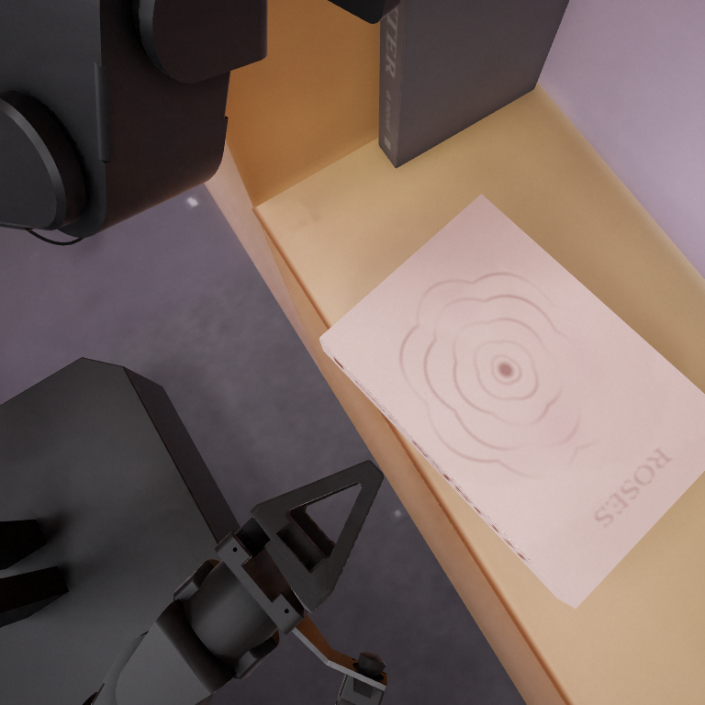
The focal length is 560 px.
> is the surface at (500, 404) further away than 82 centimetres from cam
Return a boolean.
false
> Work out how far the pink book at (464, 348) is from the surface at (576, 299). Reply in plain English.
Close to 8.6 centimetres.
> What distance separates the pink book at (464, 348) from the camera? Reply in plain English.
Somewhere near 38.3 centimetres.
